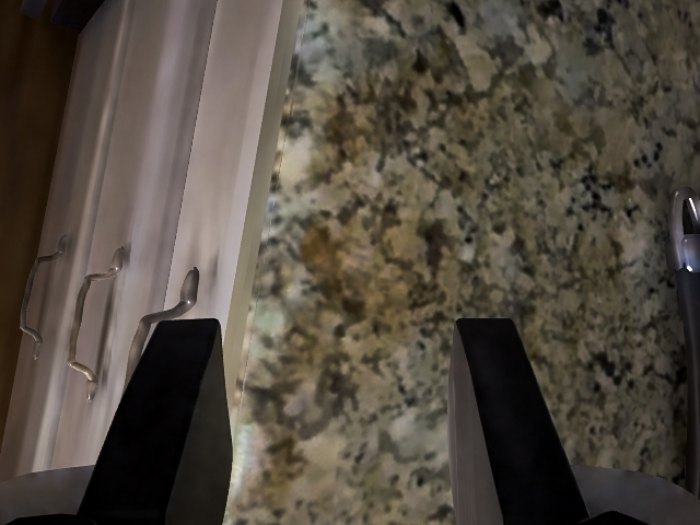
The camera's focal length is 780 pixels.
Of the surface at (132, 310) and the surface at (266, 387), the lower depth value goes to the surface at (266, 387).
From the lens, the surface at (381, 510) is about 12.4 inches away.
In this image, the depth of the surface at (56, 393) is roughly 27.5 inches.
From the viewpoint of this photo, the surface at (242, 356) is 11.5 inches away.
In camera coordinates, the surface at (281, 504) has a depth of 11.6 inches.
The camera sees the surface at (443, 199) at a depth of 12.9 inches.
